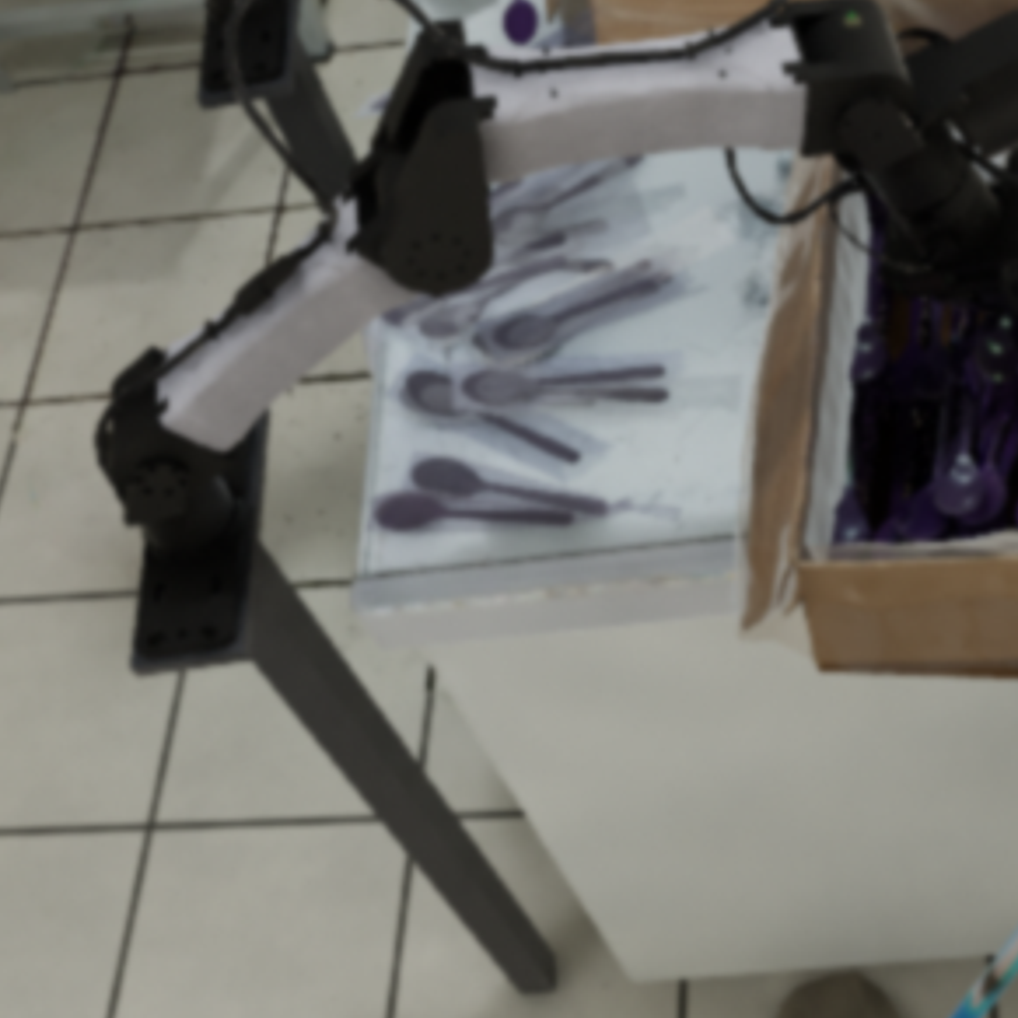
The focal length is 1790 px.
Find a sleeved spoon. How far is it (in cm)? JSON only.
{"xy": [582, 222], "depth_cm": 141.3}
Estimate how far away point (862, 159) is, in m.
1.017
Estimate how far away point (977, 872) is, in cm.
174.4
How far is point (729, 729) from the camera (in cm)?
146.5
